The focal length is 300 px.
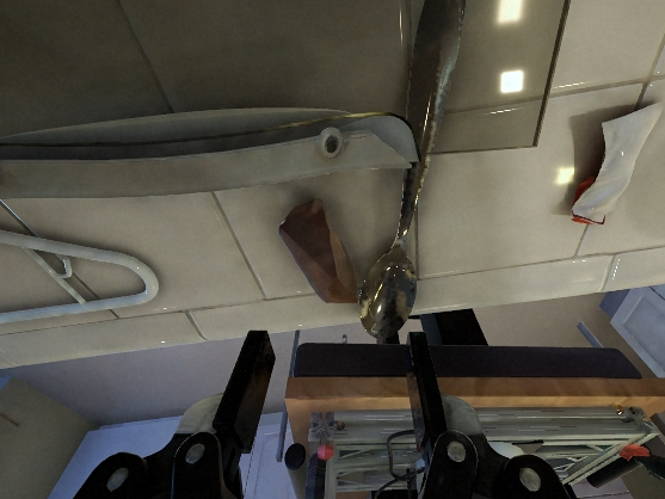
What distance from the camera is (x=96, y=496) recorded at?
0.272ft

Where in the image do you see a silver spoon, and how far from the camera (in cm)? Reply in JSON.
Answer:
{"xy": [396, 270], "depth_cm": 19.8}

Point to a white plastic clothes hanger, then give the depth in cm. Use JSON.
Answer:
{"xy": [71, 250], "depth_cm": 18.9}

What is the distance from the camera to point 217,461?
0.09 m

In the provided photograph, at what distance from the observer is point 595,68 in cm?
12.1

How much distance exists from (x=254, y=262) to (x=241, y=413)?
11.1 cm

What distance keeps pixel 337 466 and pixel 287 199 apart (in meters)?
0.44

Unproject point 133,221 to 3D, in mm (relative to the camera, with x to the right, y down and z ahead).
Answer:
(-111, -16, 183)

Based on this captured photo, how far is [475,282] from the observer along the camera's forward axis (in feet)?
0.67

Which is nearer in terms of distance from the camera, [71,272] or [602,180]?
[602,180]

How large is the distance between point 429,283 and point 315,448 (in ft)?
1.08

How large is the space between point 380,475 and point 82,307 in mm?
542

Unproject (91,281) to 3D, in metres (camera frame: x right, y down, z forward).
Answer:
(-0.155, 0.021, 0.214)

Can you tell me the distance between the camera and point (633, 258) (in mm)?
187

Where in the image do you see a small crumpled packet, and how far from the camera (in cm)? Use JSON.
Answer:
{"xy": [596, 199], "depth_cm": 15.3}

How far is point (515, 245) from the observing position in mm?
184

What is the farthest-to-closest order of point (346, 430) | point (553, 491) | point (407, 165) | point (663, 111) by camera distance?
point (346, 430) → point (663, 111) → point (407, 165) → point (553, 491)

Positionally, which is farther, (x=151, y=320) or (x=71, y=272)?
(x=151, y=320)

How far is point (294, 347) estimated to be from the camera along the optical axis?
20.73 inches

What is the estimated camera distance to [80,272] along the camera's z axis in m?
0.21

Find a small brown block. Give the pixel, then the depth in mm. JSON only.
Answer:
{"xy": [305, 230], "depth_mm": 151}
